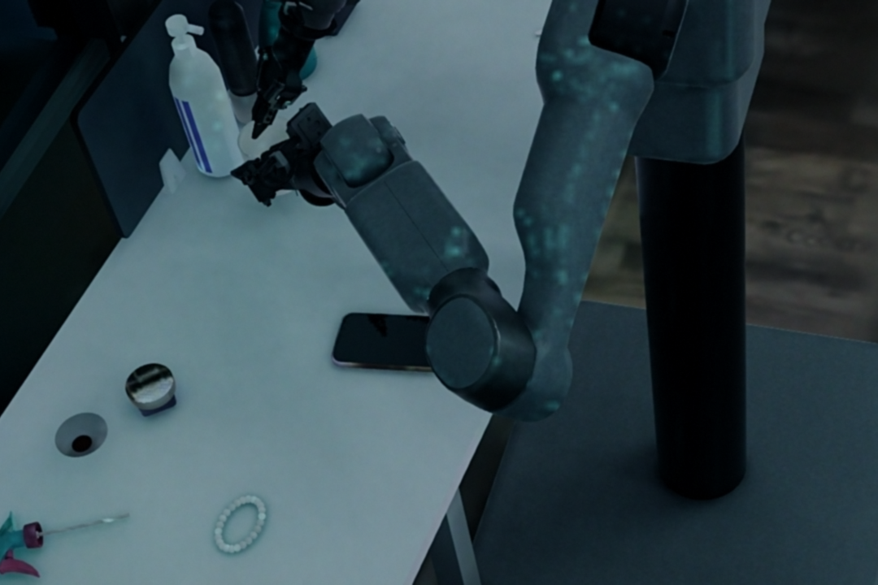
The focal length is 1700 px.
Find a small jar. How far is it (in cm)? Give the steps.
Pixel: (147, 384)
Endpoints: (142, 365), (160, 411)
Span in pixels = sqrt((160 - 142)^2 + (411 - 365)^2) = 49 px
True span: about 6.3 cm
Distance from the camera = focal length * true span / span in pixels = 1700 * 6.3 / 49 = 218.6 cm
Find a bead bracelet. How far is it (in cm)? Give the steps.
Pixel: (258, 503)
Endpoints: (219, 547), (260, 500)
Span in pixels = sqrt((260 - 219)^2 + (547 - 500)^2) = 62 px
True span: about 7.6 cm
Distance from the camera = focal length * true span / span in pixels = 1700 * 7.6 / 62 = 208.4 cm
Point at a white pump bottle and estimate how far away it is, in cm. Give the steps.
Pixel: (206, 122)
Endpoints: (175, 103), (225, 87)
Span in pixels = sqrt((225 - 175)^2 + (103 - 87)^2) = 52 px
True span: about 7.1 cm
Distance from the camera = focal length * true span / span in pixels = 1700 * 7.1 / 52 = 232.1 cm
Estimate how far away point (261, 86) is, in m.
2.267
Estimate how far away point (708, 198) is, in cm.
200.8
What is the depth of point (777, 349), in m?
2.640
